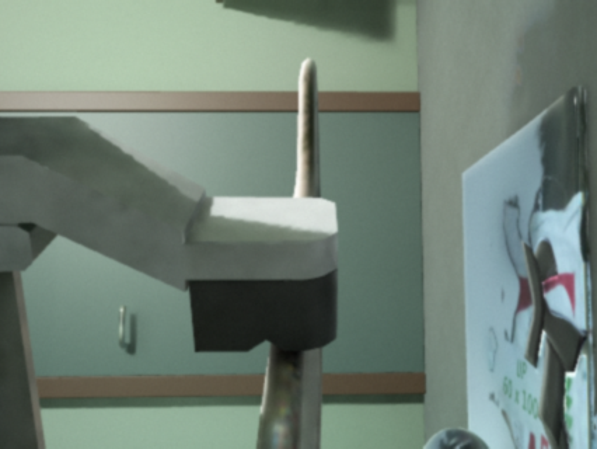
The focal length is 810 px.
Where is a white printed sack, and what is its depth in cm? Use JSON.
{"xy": [544, 164], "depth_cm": 116.6}
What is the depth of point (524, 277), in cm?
128.7
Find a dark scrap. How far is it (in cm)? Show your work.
Position in the image: (534, 352)
Edges: (532, 252), (535, 368)
Span in pixels = √((535 − 532)² + (368 − 252)²) = 116 px
True span ≈ 17.3 cm
Distance = focal length × true span / span in pixels = 810 × 17.3 / 116 = 120.8 cm
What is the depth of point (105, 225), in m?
0.093
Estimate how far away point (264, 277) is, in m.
0.096
